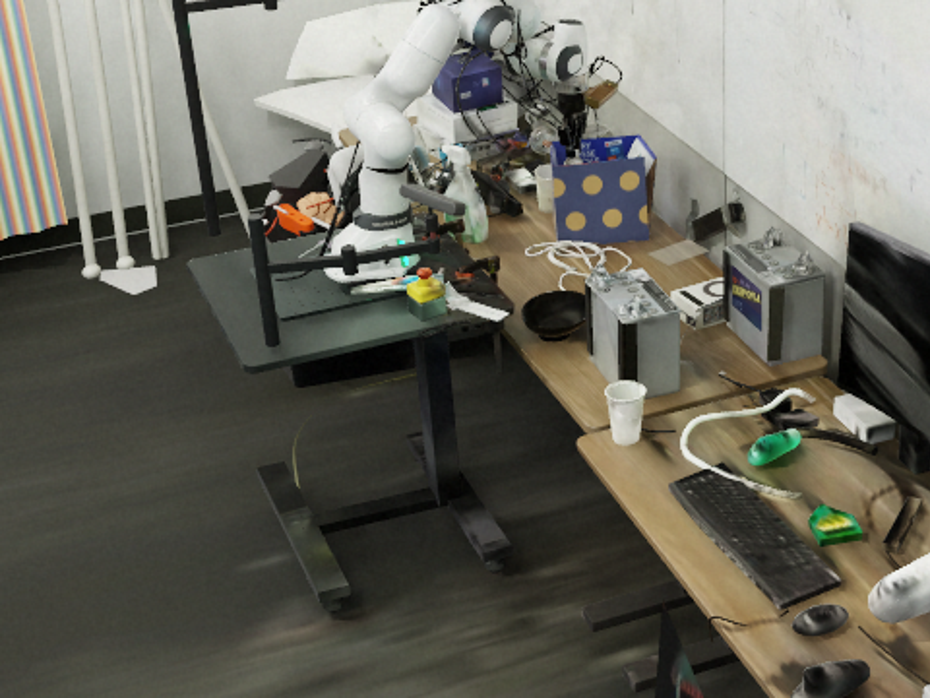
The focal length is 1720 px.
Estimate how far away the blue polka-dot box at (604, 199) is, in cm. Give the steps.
Physical size ≈ 28.5 cm
Edge pixels: (602, 137), (607, 243)
Apparent size = √((607 - 602)² + (243 - 137)²) = 106 px
Depth = focal length × physical size / apparent size = 1720 × 28.5 / 106 = 462.5 cm
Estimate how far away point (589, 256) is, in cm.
441.7
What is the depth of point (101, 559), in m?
4.350
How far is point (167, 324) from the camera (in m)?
5.477
